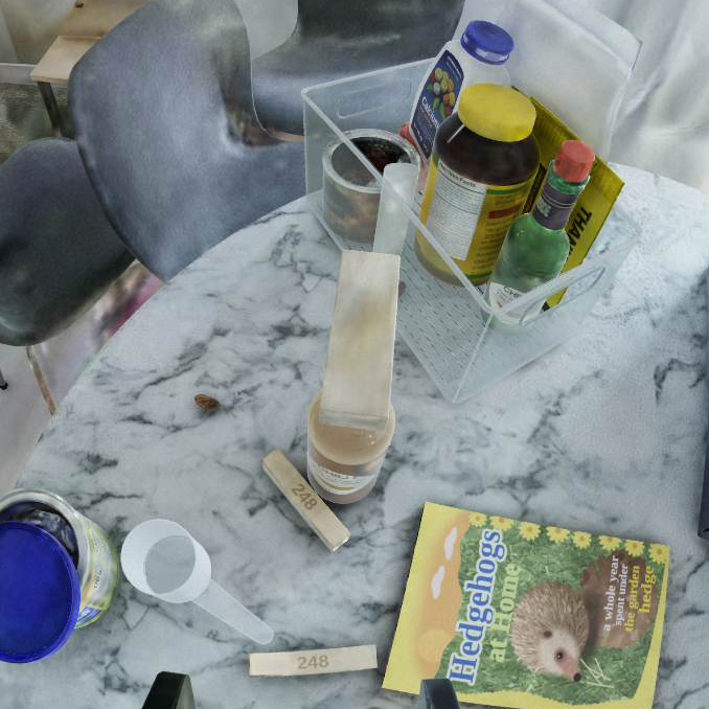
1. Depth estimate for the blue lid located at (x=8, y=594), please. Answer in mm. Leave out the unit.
260
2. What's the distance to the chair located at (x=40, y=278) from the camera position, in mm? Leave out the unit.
822
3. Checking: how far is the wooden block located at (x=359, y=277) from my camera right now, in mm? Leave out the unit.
228
